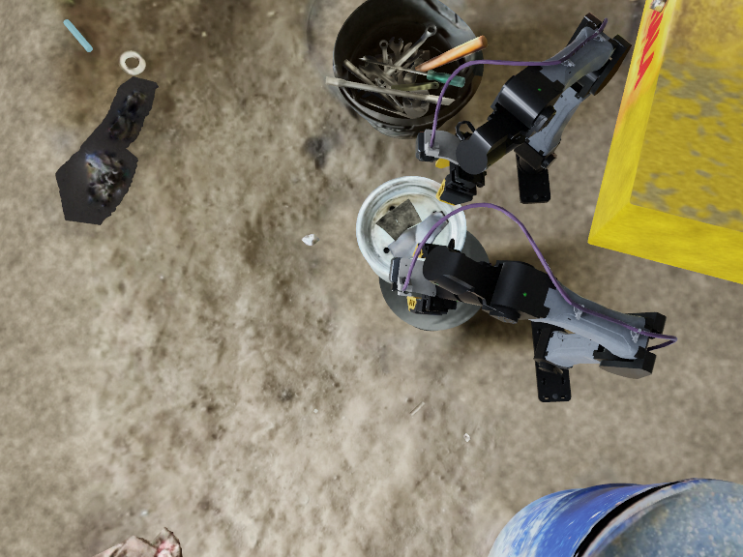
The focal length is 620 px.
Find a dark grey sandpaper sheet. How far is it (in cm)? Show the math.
Position in the image: (391, 220)
Opposite edges: (385, 231), (415, 208)
Size in the image = √((415 - 385)² + (231 - 208)²) = 38 px
Physical size ≈ 7.3 cm
Distance = focal length × physical size / size in the image = 620 × 7.3 / 38 = 119.1 cm
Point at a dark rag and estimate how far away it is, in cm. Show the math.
Position in the image: (89, 190)
Opposite edges: (64, 219), (153, 99)
Size in the image = √((153 - 64)² + (219 - 99)²) = 149 px
Physical size ≈ 37.7 cm
Distance = focal length × physical size / size in the image = 620 × 37.7 / 149 = 156.9 cm
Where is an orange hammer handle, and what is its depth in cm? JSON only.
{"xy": [460, 53], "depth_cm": 138.8}
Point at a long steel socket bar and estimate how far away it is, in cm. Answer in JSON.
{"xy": [390, 91], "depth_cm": 139.9}
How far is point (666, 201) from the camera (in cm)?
115.3
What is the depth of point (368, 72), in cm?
147.6
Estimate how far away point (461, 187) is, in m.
1.064
